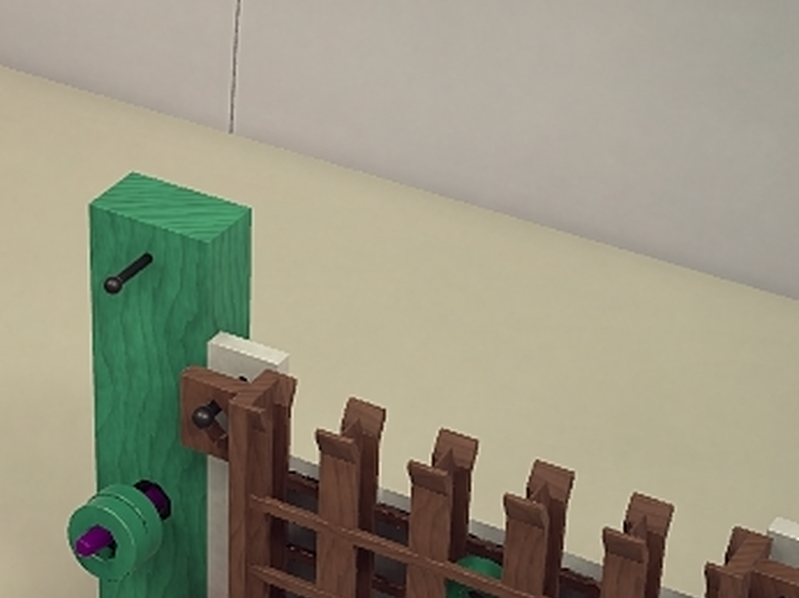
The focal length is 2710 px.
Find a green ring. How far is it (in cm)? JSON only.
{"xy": [132, 525], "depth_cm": 97.0}
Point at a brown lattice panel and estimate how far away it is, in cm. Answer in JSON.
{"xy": [432, 527], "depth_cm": 89.9}
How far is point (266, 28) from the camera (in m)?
1.475
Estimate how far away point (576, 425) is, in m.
1.272
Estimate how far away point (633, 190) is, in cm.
139.6
